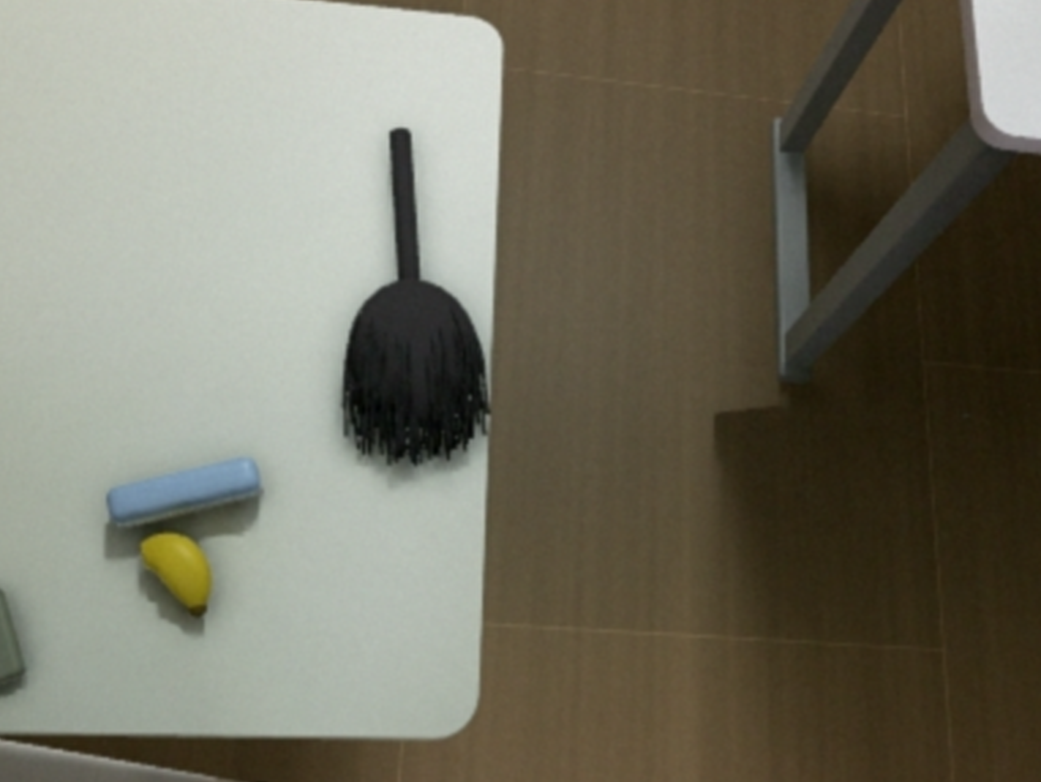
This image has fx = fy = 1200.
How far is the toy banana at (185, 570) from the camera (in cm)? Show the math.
True span: about 5.6 cm
Endpoints: (153, 536), (209, 595)
Span in pixels = sqrt((209 - 153)^2 + (595 - 536)^2) = 81 px
Depth = focal length * true span / span in pixels = 1200 * 5.6 / 81 = 83.0 cm
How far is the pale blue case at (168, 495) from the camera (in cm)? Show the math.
True span: about 10.1 cm
Endpoints: (109, 510), (259, 474)
Span in pixels = sqrt((259 - 109)^2 + (510 - 474)^2) = 154 px
Depth = focal length * true span / span in pixels = 1200 * 10.1 / 154 = 78.7 cm
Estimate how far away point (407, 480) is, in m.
0.891
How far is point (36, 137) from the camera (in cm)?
93.8
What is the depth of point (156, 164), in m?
0.946
